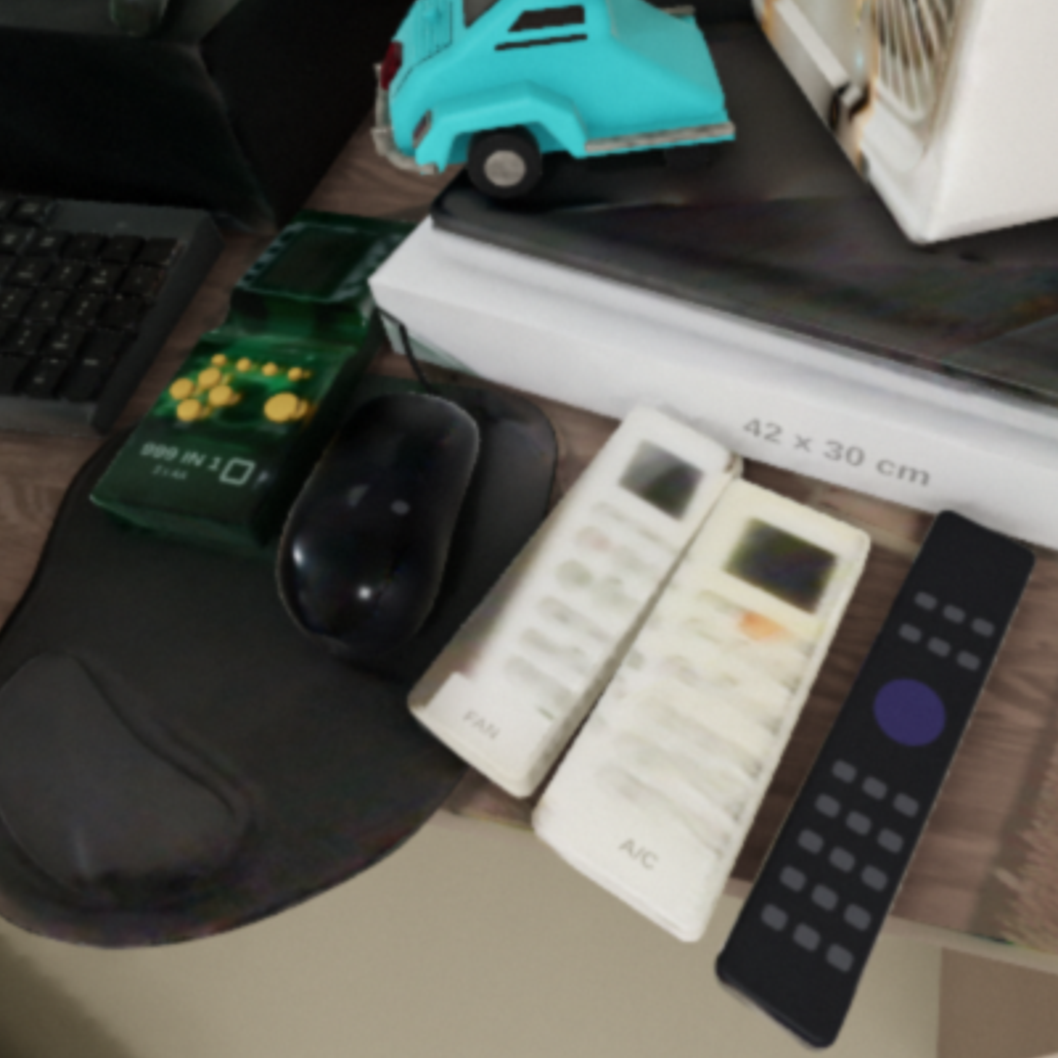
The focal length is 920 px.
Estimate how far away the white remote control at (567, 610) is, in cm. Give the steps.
True span ≈ 14.8 cm
Edges: (461, 756), (699, 431)
Apparent span = √((699 - 461)² + (756 - 431)²) = 403 px
Distance = focal length × true span / apparent span = 920 × 14.8 / 403 = 33.8 cm
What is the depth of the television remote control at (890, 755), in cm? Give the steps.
True span ≈ 17.5 cm
Edges: (766, 1020), (996, 533)
Apparent span = √((996 - 766)² + (1020 - 533)²) = 539 px
Distance = focal length × true span / apparent span = 920 × 17.5 / 539 = 29.9 cm
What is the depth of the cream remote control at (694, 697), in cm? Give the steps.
True span ≈ 14.6 cm
Edges: (610, 890), (782, 497)
Apparent span = √((782 - 610)² + (890 - 497)²) = 429 px
Distance = focal length × true span / apparent span = 920 × 14.6 / 429 = 31.3 cm
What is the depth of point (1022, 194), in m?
0.330
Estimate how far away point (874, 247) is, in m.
0.352
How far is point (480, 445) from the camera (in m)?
0.384
